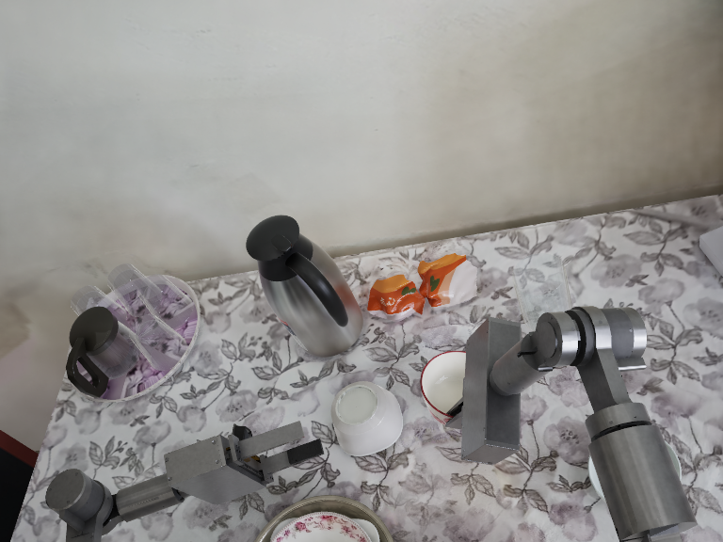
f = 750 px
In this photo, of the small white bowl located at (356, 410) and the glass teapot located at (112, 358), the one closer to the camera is the small white bowl.
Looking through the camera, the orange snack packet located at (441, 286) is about 1.28 meters away.
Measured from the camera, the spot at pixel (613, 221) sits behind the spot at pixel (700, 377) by 0.21 meters.
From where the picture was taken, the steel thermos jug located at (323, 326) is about 1.23 meters away.
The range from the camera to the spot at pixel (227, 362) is 1.37 meters.
